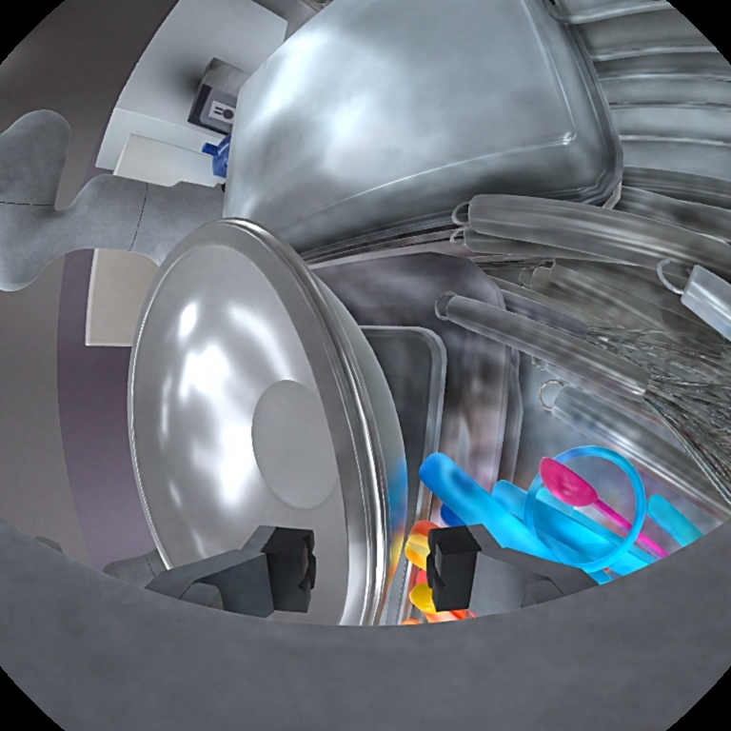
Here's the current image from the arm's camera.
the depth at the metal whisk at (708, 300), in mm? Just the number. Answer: 54
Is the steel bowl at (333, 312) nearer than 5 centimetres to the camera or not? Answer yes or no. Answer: no
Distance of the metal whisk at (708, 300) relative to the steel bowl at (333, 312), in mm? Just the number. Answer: 113
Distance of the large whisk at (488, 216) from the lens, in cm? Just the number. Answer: 11.0
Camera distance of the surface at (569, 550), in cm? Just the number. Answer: 10.8
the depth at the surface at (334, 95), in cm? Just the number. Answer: 15.0
